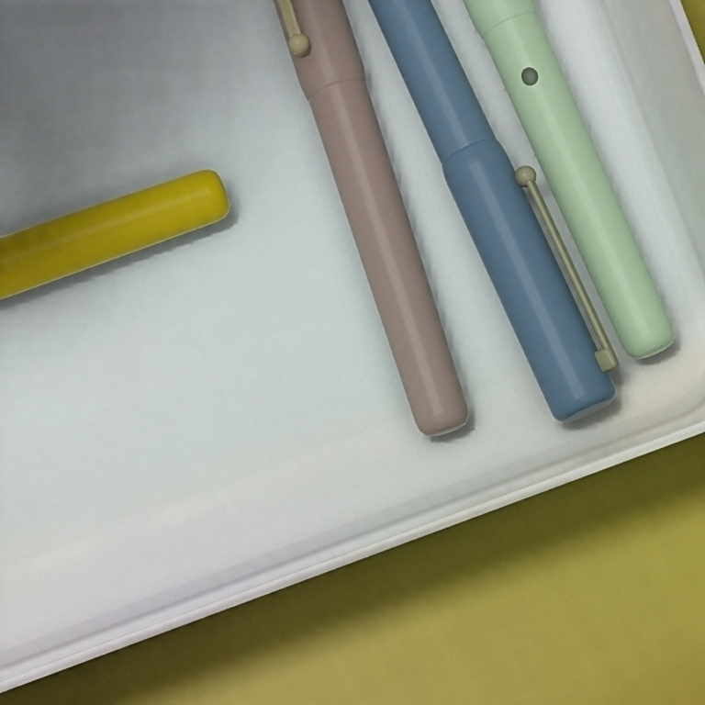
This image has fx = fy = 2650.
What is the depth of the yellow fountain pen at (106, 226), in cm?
55.8
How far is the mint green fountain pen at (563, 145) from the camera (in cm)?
57.2
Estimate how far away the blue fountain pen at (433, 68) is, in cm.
59.4
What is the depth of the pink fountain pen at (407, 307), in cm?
57.2
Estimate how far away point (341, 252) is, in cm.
57.7
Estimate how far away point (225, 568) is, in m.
0.563
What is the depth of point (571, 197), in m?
0.567
